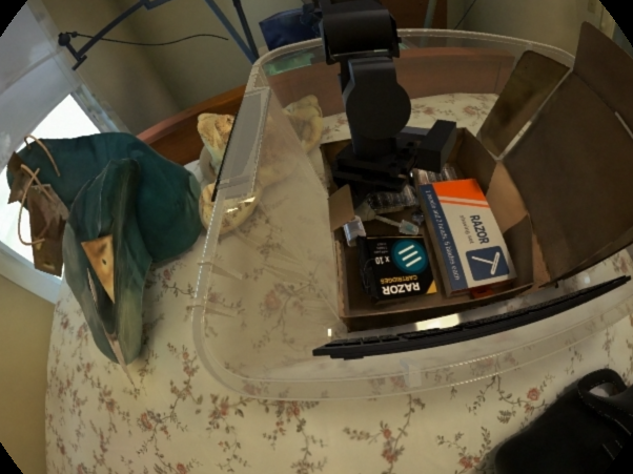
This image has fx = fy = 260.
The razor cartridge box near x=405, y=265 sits 13.4 inches from the camera.
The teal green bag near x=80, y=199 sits 9.5 inches from the camera.
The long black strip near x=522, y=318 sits 7.4 inches from the camera.
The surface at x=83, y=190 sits 9.7 inches from the camera.
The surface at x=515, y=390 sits 9.4 inches from the camera.
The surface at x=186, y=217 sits 16.4 inches from the camera.
